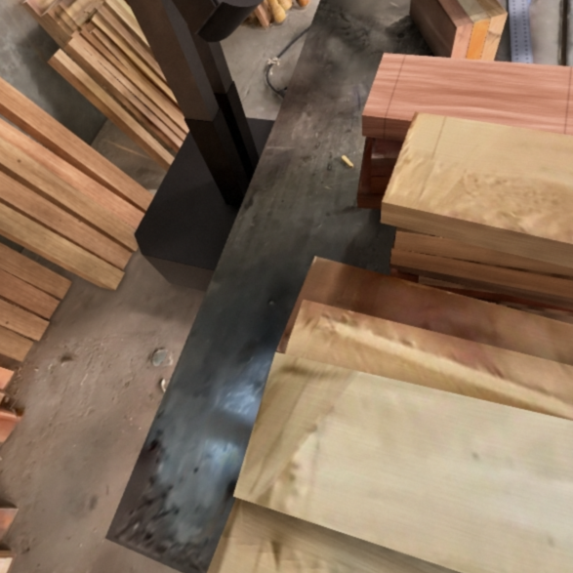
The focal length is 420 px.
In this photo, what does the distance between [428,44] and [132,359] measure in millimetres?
1243

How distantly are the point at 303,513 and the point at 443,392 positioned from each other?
0.319ft

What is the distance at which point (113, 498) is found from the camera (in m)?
1.245

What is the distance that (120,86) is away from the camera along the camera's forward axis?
4.757 feet

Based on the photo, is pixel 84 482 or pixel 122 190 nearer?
pixel 84 482

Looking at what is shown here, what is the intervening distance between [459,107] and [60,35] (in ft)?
5.300

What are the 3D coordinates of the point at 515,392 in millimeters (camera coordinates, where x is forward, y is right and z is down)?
(244, 134, 62)

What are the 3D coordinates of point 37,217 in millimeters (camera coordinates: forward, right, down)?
(1397, -829, -232)

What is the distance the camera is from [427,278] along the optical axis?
14.72 inches

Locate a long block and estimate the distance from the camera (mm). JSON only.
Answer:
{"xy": [331, 458], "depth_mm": 224}

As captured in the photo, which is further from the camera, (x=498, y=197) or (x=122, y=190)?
(x=122, y=190)

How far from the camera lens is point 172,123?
5.200 feet

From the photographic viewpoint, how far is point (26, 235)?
1.375 meters

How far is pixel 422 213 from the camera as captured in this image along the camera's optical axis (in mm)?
256

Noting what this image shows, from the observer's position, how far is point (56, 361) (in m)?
1.472

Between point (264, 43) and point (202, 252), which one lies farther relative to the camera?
point (264, 43)

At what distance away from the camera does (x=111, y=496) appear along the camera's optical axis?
49.16 inches

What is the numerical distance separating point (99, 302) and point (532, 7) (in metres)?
1.494
